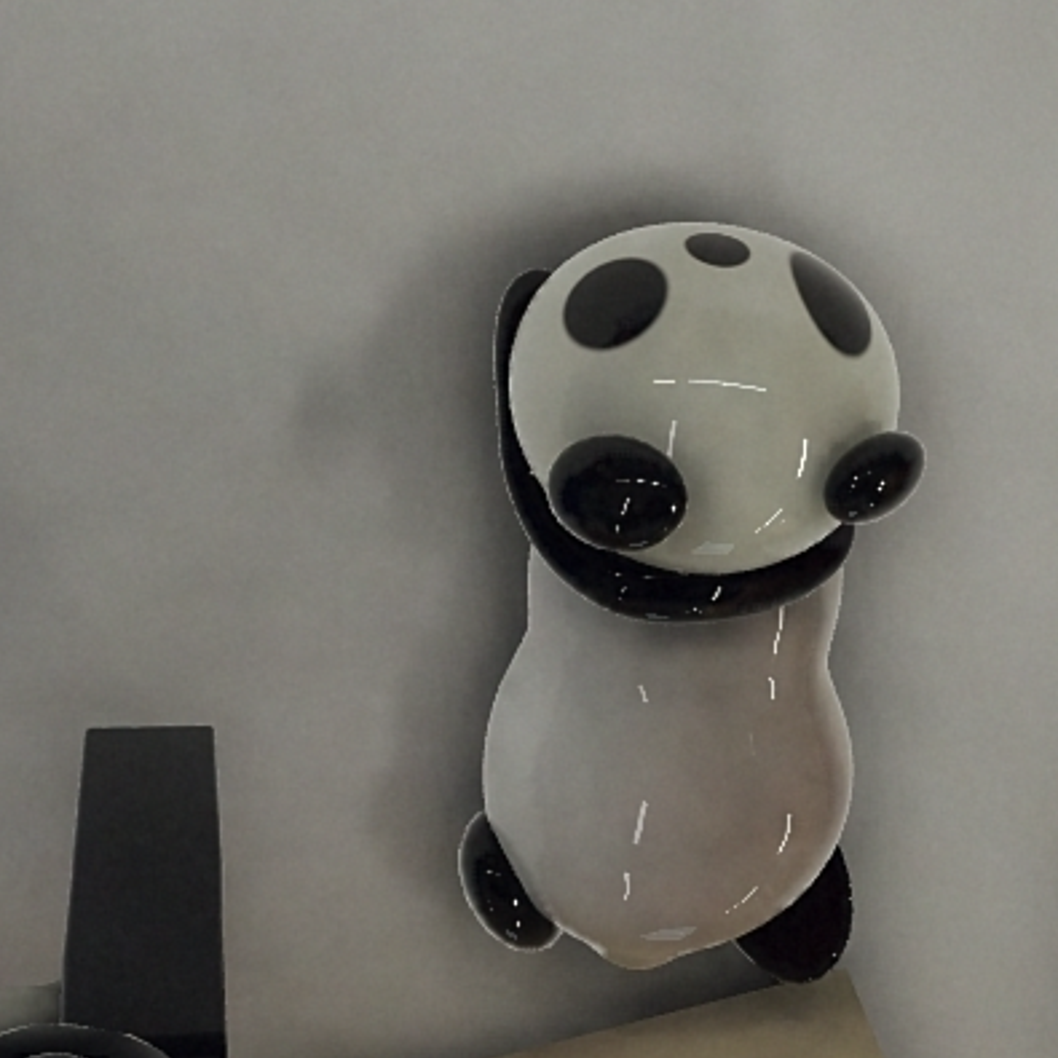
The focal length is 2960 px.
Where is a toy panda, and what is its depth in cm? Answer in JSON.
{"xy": [700, 443], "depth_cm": 17.6}
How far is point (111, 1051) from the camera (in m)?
0.123
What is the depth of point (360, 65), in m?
0.190
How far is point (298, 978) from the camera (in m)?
0.212
